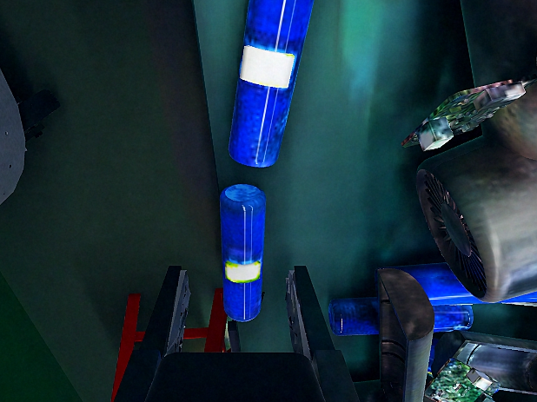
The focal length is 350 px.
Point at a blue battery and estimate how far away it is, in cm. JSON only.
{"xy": [276, 63], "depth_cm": 9.7}
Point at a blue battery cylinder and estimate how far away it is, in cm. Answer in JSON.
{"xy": [238, 306], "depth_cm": 15.5}
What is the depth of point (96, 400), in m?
1.615
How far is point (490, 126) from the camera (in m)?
0.103
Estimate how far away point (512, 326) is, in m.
0.189
